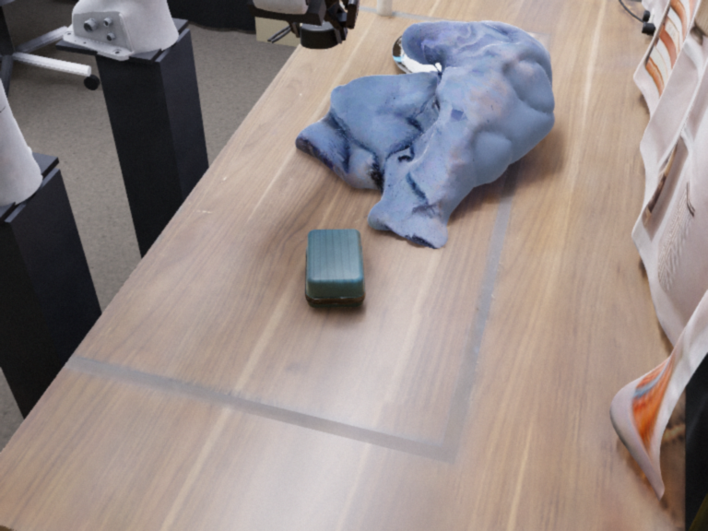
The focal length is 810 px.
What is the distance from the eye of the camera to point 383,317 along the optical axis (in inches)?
42.28

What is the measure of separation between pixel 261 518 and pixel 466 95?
0.692m

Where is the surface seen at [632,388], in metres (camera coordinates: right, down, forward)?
(0.313, 0.138, 0.916)

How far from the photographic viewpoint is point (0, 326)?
1408 mm

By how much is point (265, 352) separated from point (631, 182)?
2.159ft

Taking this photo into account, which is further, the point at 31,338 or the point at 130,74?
the point at 130,74

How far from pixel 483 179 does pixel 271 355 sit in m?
0.441

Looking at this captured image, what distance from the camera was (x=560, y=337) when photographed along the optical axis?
41.36 inches

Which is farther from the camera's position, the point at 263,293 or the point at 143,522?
the point at 263,293

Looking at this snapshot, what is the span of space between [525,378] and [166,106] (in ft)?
3.198

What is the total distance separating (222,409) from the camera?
96.2 cm

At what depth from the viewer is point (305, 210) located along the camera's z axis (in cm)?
123.5

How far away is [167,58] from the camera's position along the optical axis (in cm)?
159.2

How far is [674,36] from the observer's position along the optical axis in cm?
132.1

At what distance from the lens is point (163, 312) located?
107.7cm

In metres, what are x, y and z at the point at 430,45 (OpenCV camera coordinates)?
(0.123, -0.351, 1.300)

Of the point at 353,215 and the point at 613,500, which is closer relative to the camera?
the point at 613,500
